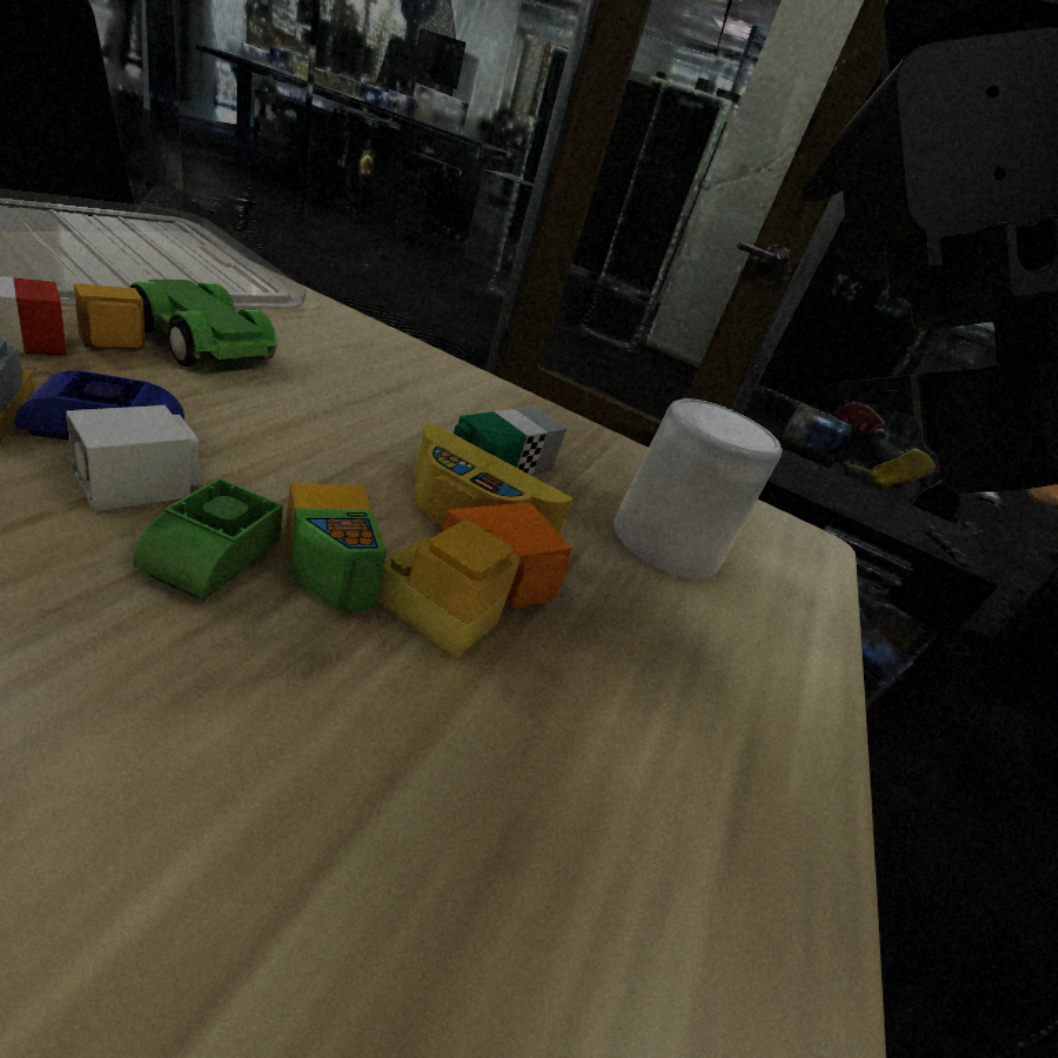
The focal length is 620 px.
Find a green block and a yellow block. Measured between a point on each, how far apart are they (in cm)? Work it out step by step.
Green block: pixel (192, 542), depth ~ 23.9 cm
Yellow block: pixel (422, 582), depth ~ 25.2 cm
Gap across the image ~ 8.8 cm
Depth gap = 25.2 - 23.9 = 1.3 cm
Distance = sqrt(gap across the image**2 + depth gap**2) = sqrt(8.8**2 + 1.3**2) = 8.9 cm
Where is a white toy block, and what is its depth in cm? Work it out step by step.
Pixel: (139, 447)
Edge pixels: (71, 462), (199, 447)
Size in pixels = sqrt((199 - 71)**2 + (462 - 447)**2) = 129 px
Real size ~ 5.5 cm
Distance = focal length * real size / size in pixels = 620 * 5.5 / 129 = 26.4 cm
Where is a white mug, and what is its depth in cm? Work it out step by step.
Pixel: (707, 500)
Edge pixels: (656, 567), (734, 412)
Size in pixels = sqrt((734 - 656)**2 + (567 - 412)**2) = 174 px
Real size ~ 10.2 cm
Distance = focal length * real size / size in pixels = 620 * 10.2 / 174 = 36.3 cm
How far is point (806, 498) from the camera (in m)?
1.847
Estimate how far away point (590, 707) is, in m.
0.258
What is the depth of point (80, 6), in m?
0.956
